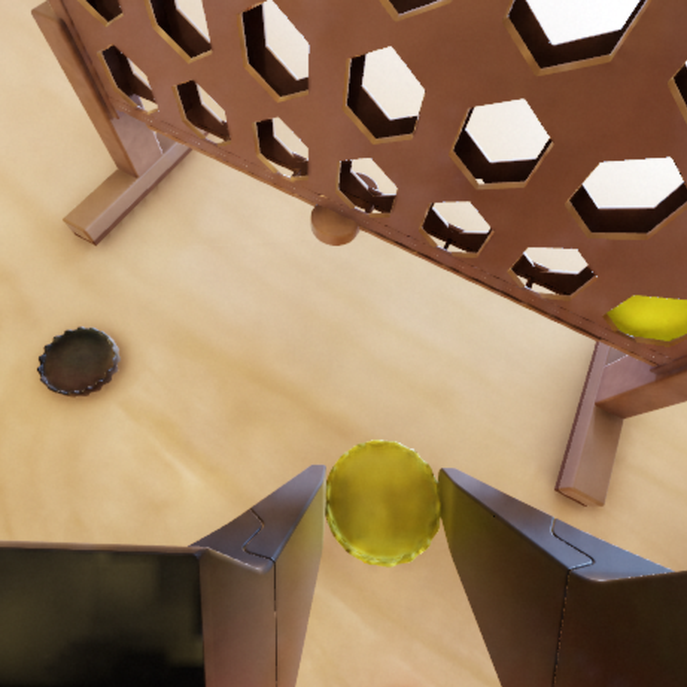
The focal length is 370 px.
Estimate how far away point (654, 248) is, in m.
0.100
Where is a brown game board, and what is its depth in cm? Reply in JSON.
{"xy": [635, 78], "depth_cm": 7.5}
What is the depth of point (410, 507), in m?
0.101
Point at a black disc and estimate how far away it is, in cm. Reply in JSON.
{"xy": [63, 373], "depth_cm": 16.3}
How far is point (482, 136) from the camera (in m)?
0.244
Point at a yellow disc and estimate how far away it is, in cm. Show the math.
Location: (376, 499)
Edges: (326, 500), (440, 506)
Span in the image = √((440 − 326)² + (506 − 500)²) = 114 px
True span ≈ 3.1 cm
Distance = focal length × true span / span in the image = 370 × 3.1 / 114 = 10.1 cm
